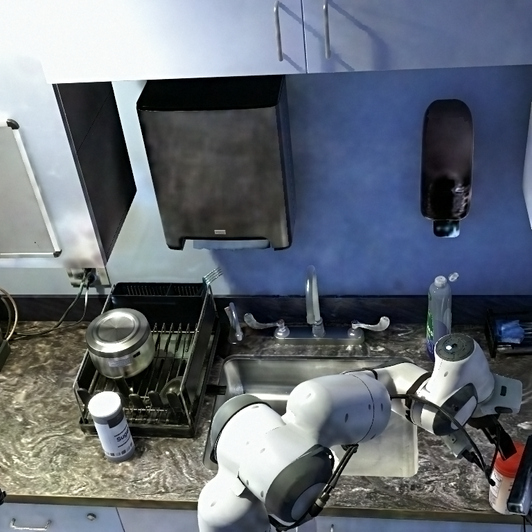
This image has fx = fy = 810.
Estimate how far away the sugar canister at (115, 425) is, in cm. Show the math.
Physical size ≈ 7.2 cm
Edge pixels: (97, 432), (126, 422)
Apparent size = √((126 - 97)² + (432 - 422)²) = 31 px
Depth = focal length · physical size / apparent size = 810 · 7.2 / 31 = 188.1 cm
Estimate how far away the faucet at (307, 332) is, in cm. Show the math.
Physical size ≈ 24.9 cm
Edge pixels: (273, 332), (363, 332)
Apparent size = 363 - 273 = 90 px
Depth = focal length · physical size / apparent size = 810 · 24.9 / 90 = 224.1 cm
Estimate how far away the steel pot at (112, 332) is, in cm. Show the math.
Physical size ≈ 19.6 cm
Edge pixels: (96, 317), (147, 371)
Apparent size = √((147 - 96)² + (371 - 317)²) = 74 px
Depth = focal length · physical size / apparent size = 810 · 19.6 / 74 = 214.5 cm
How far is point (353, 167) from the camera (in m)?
1.999
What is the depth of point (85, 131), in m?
1.760
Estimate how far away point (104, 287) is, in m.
2.354
